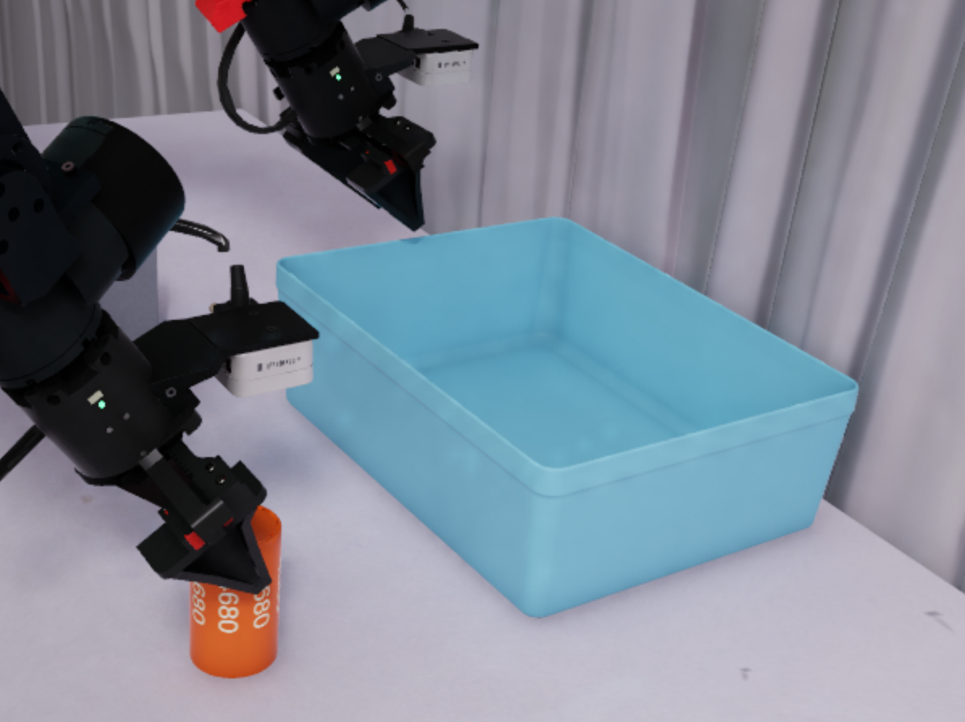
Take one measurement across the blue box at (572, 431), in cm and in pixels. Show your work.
Physical span: about 38.6 cm
Opposite edges: (276, 264), (767, 541)
Span in pixels = sqrt((767 - 276)^2 + (541 - 264)^2) = 564 px
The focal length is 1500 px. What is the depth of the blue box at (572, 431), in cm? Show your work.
Depth = focal length * physical span / span in pixels = 1500 * 38.6 / 564 = 102.7 cm
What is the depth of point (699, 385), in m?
1.069
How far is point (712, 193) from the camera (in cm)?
109.0
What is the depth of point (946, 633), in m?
0.900
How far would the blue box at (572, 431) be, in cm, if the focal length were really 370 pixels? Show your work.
Depth = focal length * physical span / span in pixels = 370 * 38.6 / 564 = 25.3 cm
